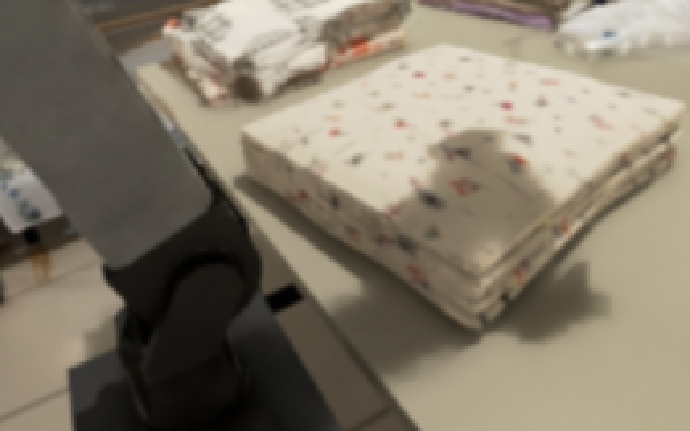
Q: Which object, the point at (x=141, y=149) or the white printed folded fabric near (x=244, y=40), has more distance to the camera?
A: Given the point at (x=141, y=149) and the white printed folded fabric near (x=244, y=40), the farther one from the lens is the white printed folded fabric near (x=244, y=40).
Q: Find the depth of the point at (x=345, y=173). Report lengths in cm.
A: Measured from the camera, the point at (x=345, y=173) is 42.3cm away.
Q: Which of the point at (x=6, y=35) or the point at (x=524, y=202) is the shorter distance from the camera?
A: Comparing how far the point at (x=6, y=35) and the point at (x=524, y=202) are from the camera, the nearer is the point at (x=6, y=35).
Q: Would you say the point at (x=556, y=218) sits under 80cm away from the camera? True or false?
A: true
Q: What's the camera depth reading for the point at (x=96, y=236)? Report lengths in cm.
A: From the viewpoint of this photo, the point at (x=96, y=236) is 22.6cm away.
Q: Compute the depth of the point at (x=448, y=96) in camera coordinates. Report lengths in cm.
A: The estimated depth of the point at (x=448, y=96) from the camera is 50.4cm.
Q: Compute the norm of the vector from the white printed folded fabric near (x=244, y=40) to the point at (x=556, y=218). Report lengths in cm.
A: The white printed folded fabric near (x=244, y=40) and the point at (x=556, y=218) sit about 49.4cm from each other.
